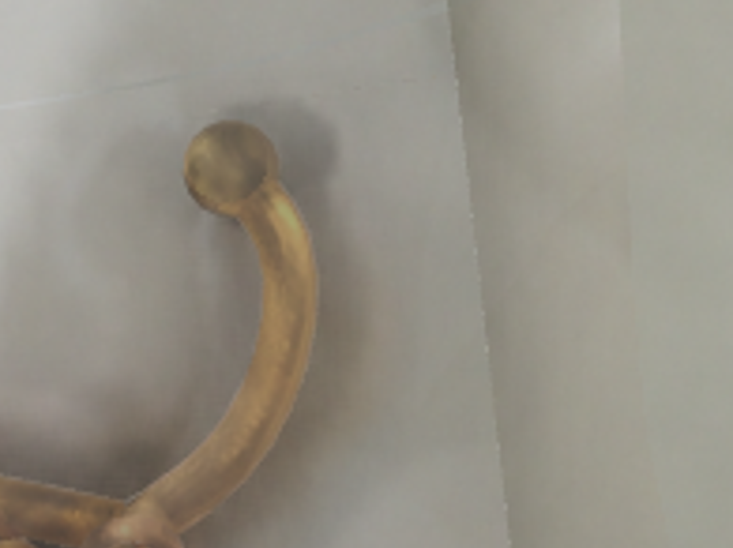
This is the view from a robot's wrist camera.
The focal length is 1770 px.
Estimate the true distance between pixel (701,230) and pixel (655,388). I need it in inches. 0.5 inches
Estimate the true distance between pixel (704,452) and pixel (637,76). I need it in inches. 1.2 inches
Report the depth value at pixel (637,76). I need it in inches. 5.7 inches
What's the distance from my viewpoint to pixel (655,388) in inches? 5.8 inches
